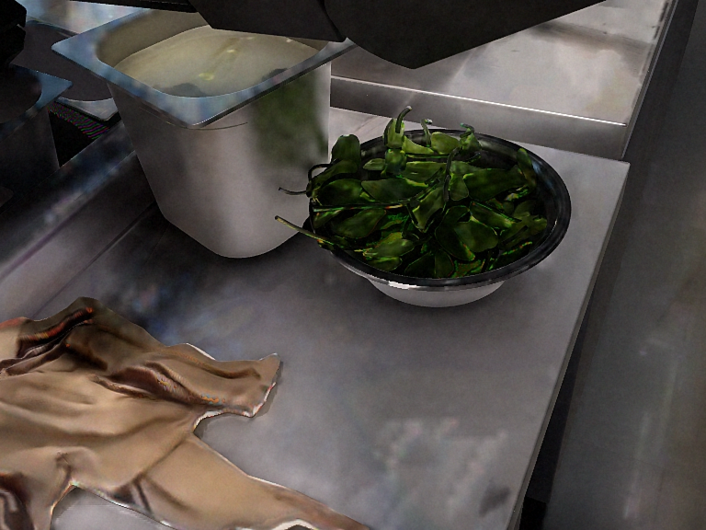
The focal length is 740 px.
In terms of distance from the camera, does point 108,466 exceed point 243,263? No
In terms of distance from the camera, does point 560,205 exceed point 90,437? Yes
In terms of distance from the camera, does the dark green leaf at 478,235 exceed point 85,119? No
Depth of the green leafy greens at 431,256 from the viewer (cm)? 49.0 cm
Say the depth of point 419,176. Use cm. 52.3 cm
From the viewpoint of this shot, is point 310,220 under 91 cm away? Yes
